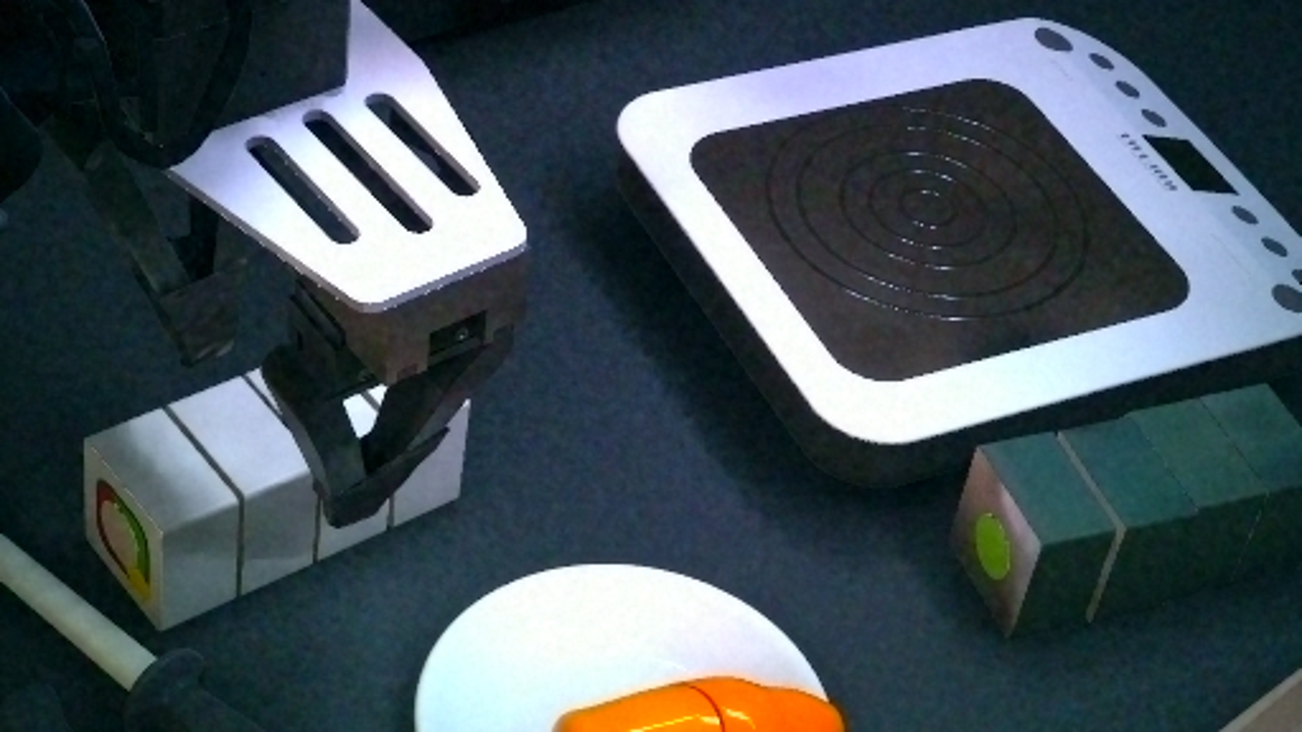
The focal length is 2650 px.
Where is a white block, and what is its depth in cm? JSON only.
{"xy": [265, 484], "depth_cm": 63.3}
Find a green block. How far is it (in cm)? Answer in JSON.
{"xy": [1178, 428], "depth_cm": 69.0}
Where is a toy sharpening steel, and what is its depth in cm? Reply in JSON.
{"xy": [174, 679], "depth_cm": 60.9}
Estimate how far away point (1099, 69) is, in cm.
81.4
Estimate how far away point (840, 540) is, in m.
0.697
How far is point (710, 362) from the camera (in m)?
0.740
